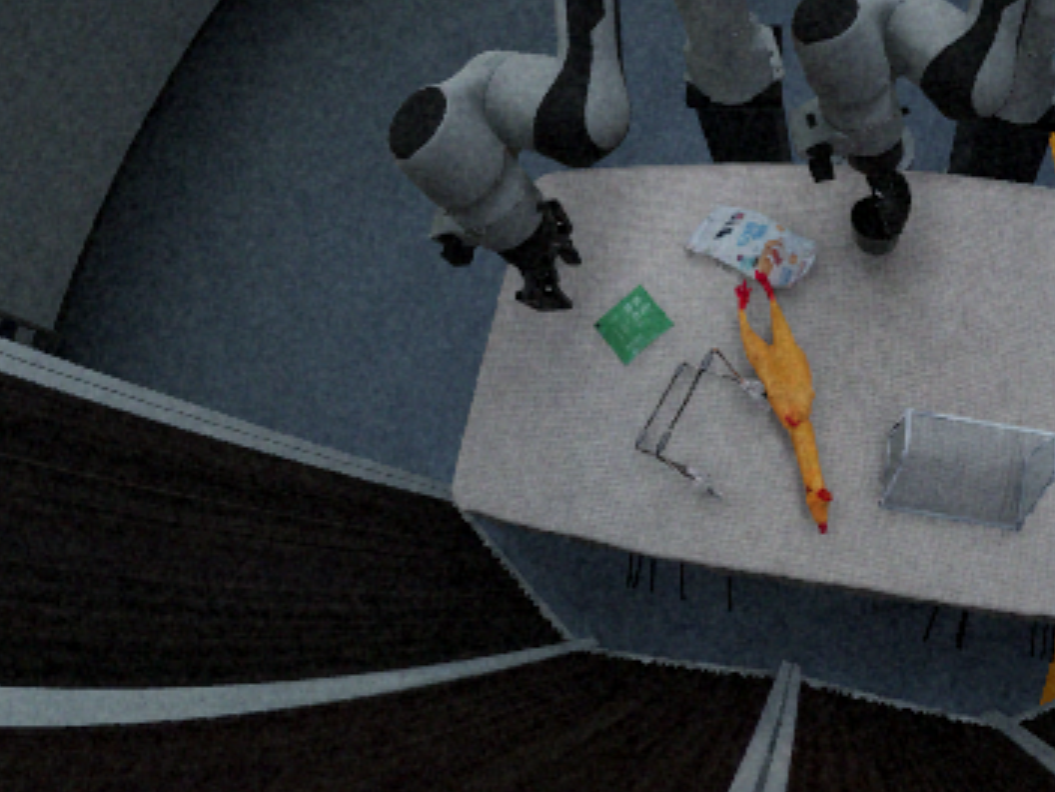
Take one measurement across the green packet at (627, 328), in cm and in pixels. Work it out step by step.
Physical size ≈ 9.2 cm
Edge pixels: (610, 344), (655, 305)
Size in pixels = √((655 - 610)² + (344 - 305)²) = 60 px
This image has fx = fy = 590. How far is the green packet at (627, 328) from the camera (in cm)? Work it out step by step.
Depth = focal length × physical size / size in pixels = 590 × 9.2 / 60 = 90.5 cm
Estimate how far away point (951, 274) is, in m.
0.665
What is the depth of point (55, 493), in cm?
56.8
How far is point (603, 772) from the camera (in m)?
0.557
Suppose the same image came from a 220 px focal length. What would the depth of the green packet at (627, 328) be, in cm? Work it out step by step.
Depth = focal length × physical size / size in pixels = 220 × 9.2 / 60 = 33.7 cm
